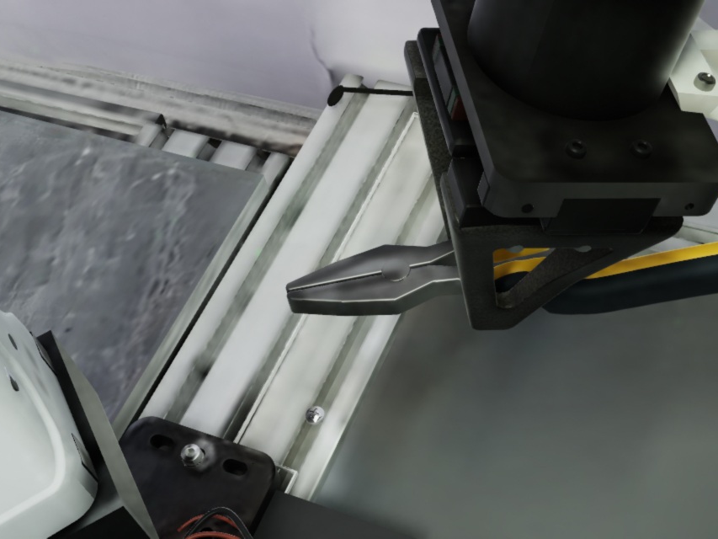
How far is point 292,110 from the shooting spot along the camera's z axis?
650 millimetres

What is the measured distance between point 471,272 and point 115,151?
306 mm

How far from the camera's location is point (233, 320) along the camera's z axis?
530mm

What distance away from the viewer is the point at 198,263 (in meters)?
0.535

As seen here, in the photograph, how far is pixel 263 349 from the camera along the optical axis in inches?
19.95

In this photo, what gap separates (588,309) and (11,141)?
0.362 meters

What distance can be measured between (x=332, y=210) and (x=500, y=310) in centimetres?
19.8

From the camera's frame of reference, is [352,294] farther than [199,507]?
No

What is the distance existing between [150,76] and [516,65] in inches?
16.94

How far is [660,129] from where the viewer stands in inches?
11.84

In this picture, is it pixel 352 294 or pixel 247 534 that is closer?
pixel 352 294

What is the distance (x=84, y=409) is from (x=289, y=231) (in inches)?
9.96

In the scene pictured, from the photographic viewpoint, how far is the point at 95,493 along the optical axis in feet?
0.975

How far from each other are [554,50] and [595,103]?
20 millimetres

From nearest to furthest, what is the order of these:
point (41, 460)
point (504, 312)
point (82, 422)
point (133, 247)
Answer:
1. point (41, 460)
2. point (82, 422)
3. point (504, 312)
4. point (133, 247)

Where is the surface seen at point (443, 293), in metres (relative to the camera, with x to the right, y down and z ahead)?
(0.029, 0.008, 0.384)

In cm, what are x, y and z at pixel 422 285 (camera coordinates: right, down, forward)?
(2.1, 0.6, 37.9)

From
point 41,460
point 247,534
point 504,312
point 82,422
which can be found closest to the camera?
point 41,460

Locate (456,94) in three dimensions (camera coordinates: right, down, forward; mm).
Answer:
(27, -48, 310)

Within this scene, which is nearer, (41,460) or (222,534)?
(41,460)

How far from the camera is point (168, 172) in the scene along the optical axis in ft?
1.886

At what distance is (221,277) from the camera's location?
1.816 ft

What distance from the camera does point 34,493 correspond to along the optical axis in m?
0.280
